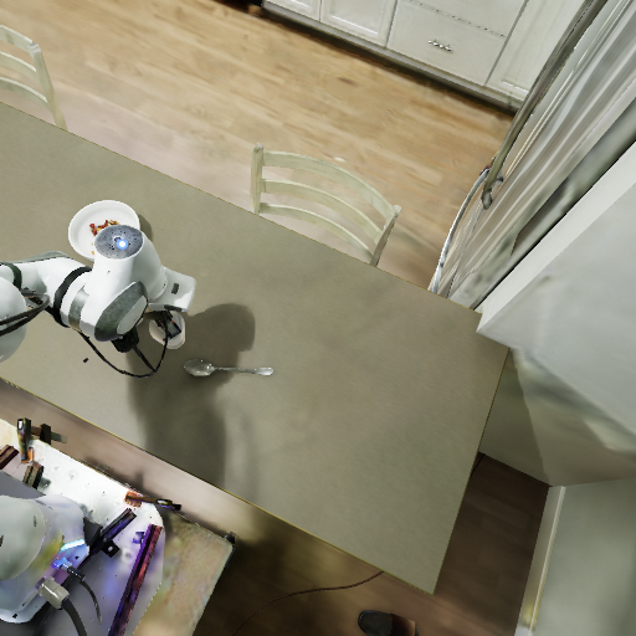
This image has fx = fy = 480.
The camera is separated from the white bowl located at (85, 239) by 46.0 inches.
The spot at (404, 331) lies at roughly 46.3 inches from the camera.
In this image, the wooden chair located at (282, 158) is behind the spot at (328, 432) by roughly 11.5 inches.
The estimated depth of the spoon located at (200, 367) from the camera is 42.9 inches.
